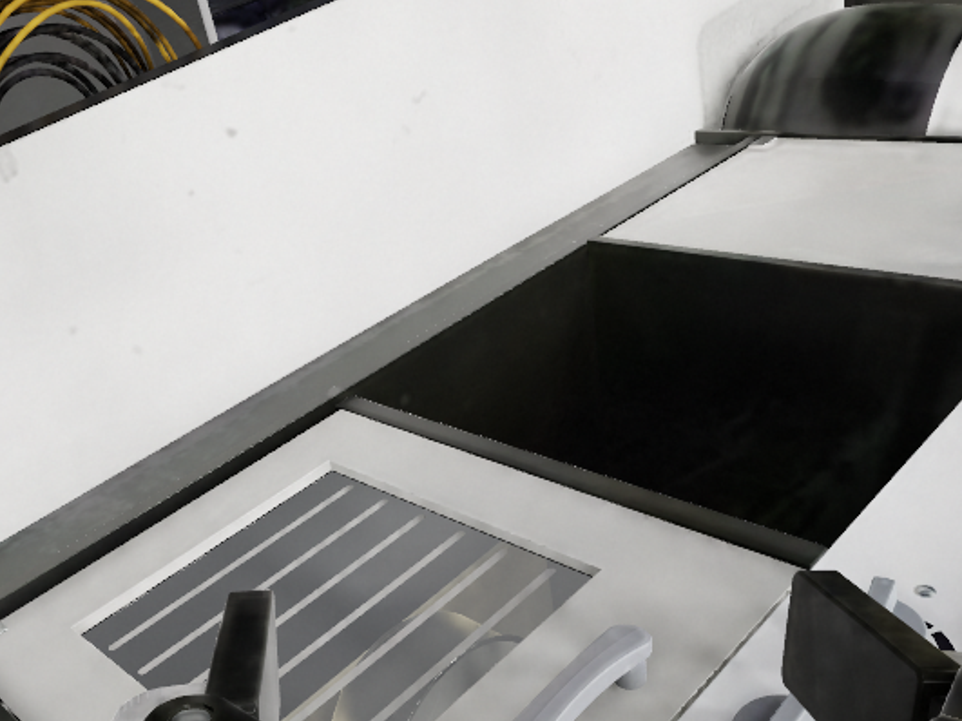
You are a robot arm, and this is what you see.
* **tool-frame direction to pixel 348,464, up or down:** down
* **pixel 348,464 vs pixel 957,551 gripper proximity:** pixel 957,551
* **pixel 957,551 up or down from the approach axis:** down
